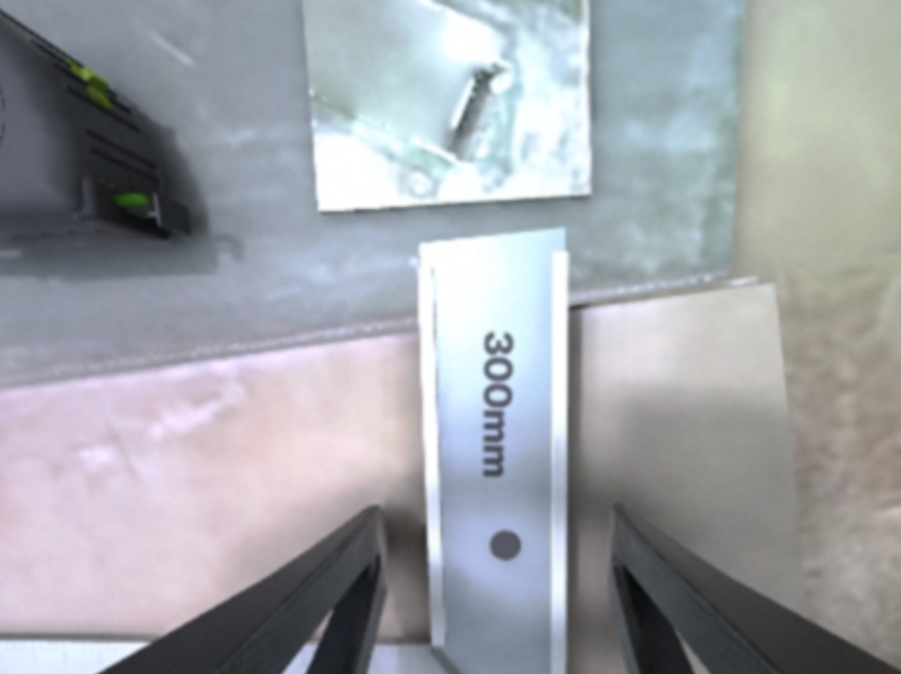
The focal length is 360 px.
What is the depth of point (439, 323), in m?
0.087
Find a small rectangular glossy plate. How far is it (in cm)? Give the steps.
Pixel: (461, 130)
Edge pixels: (309, 100), (589, 83)
Size in pixels = sqrt((589 - 309)^2 + (100 - 83)^2) = 281 px
Physical size ≈ 10.2 cm
Depth = focal length * physical size / size in pixels = 360 * 10.2 / 281 = 13.1 cm
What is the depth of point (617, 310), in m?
0.096
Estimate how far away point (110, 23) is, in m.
0.134
